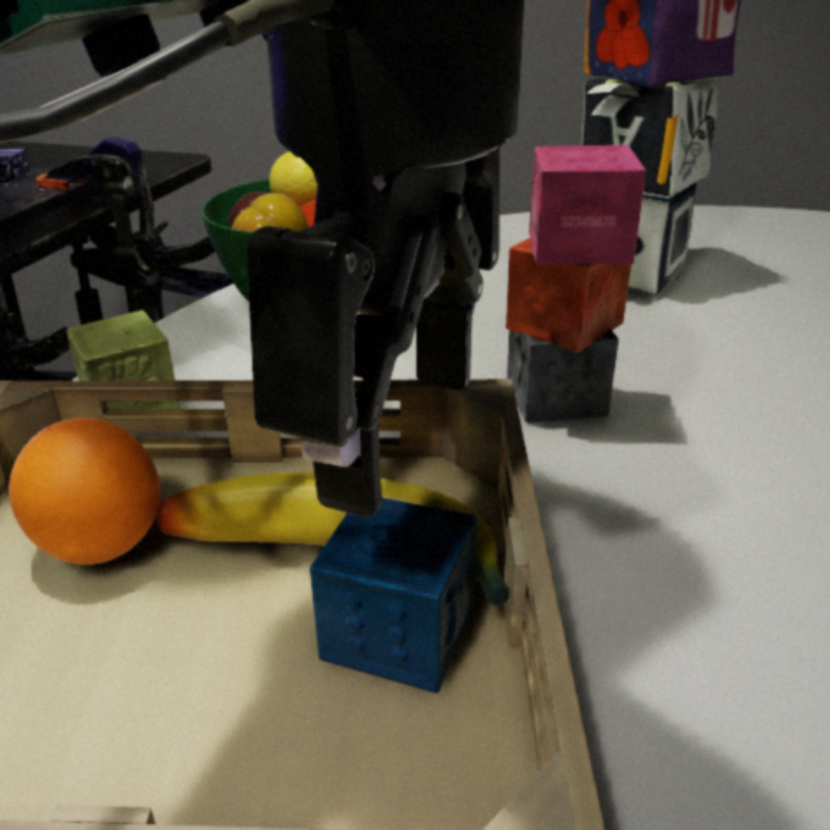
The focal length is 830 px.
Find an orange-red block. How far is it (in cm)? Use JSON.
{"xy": [549, 290], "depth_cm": 48.2}
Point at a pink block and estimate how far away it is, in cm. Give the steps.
Pixel: (571, 183)
Edge pixels: (530, 205), (641, 205)
Apparent size = 641 - 530 = 111 px
Actual size ~ 6.3 cm
Depth = focal length * actual size / apparent size = 830 * 6.3 / 111 = 47.1 cm
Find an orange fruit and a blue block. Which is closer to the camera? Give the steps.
Orange fruit: pixel (94, 503), depth ~ 37.9 cm
Blue block: pixel (389, 605), depth ~ 32.5 cm
Depths: 32.5 < 37.9
Closer: blue block
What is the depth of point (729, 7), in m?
0.583
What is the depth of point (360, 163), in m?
0.228
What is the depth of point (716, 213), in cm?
84.9
